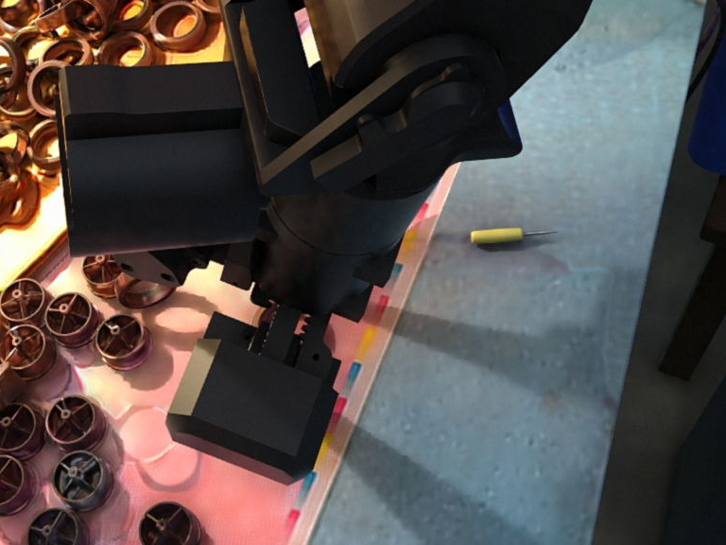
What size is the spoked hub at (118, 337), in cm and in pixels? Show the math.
Real size ≈ 3.0 cm
Edges: (103, 322), (143, 363)
Size in pixels = sqrt((143 - 103)^2 + (363 - 322)^2) = 57 px
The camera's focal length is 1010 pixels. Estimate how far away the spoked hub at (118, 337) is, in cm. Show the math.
Depth = focal length * real size / size in pixels = 1010 * 3.0 / 57 = 53.2 cm
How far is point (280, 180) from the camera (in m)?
0.289
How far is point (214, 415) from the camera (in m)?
0.392
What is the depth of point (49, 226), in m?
0.567
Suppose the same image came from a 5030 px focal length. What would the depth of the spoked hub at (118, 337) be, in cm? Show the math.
Depth = focal length * real size / size in pixels = 5030 * 3.0 / 57 = 264.7 cm
